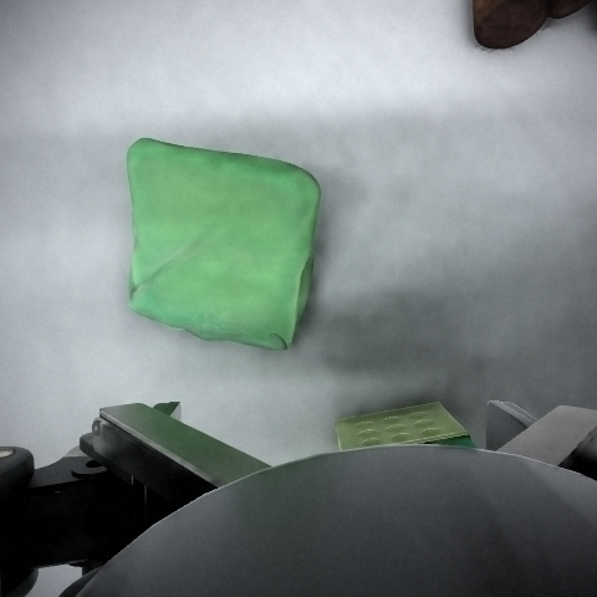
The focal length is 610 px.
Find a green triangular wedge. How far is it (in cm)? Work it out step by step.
Location: (212, 223)
Edges: (133, 231), (313, 261)
Apparent size = √((313 − 133)² + (261 − 231)²) = 182 px
Physical size ≈ 7.9 cm
Distance from the camera = focal length × physical size ÷ apparent size = 610 × 7.9 ÷ 182 = 26.5 cm
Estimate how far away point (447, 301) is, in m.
0.302
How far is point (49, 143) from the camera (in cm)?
29.7
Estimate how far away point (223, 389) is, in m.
0.306
